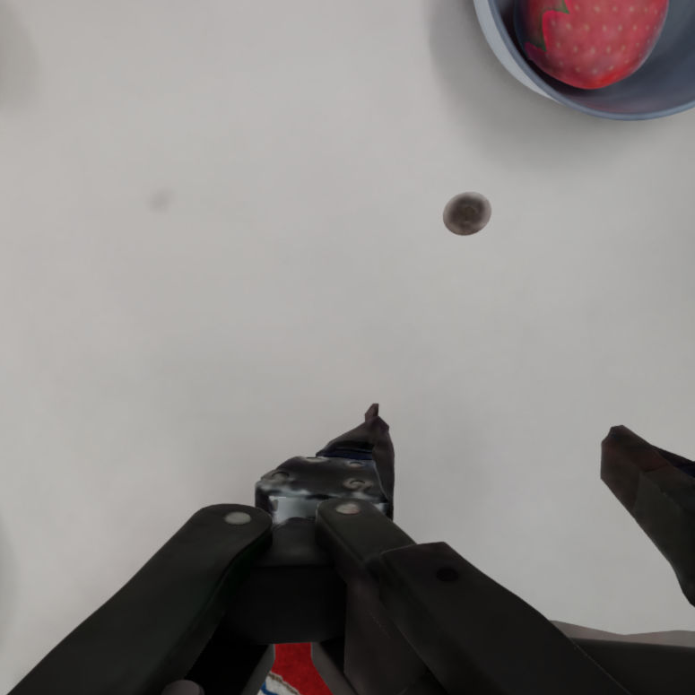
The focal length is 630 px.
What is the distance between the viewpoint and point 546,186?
0.933ft

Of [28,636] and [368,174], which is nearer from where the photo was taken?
[368,174]

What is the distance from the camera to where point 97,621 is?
73mm

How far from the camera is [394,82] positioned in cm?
26.7

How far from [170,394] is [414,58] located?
0.192m

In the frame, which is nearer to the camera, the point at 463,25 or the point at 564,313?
the point at 463,25

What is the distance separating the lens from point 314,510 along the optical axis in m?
0.119

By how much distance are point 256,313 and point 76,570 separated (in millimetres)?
194

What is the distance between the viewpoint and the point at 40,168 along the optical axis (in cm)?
27.4

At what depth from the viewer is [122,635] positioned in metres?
0.070

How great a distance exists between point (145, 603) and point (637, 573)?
14.26 inches

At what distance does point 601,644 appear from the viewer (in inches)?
3.08

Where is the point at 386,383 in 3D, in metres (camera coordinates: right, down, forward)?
(0.020, 0.019, 0.317)

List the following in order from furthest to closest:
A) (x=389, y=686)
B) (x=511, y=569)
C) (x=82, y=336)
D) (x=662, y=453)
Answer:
(x=511, y=569), (x=82, y=336), (x=662, y=453), (x=389, y=686)

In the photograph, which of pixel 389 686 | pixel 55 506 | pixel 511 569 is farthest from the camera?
pixel 511 569

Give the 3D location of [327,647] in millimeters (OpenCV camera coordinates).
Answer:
(-3, 51, 104)

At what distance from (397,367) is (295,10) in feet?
0.534

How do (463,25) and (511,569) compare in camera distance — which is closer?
(463,25)

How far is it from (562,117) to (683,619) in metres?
0.304

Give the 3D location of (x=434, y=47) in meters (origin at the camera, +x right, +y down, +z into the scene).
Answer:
(0.035, -0.122, 0.263)

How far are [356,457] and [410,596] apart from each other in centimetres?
7.9

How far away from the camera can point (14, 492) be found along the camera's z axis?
33.5 centimetres

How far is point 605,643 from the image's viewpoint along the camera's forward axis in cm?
7.9
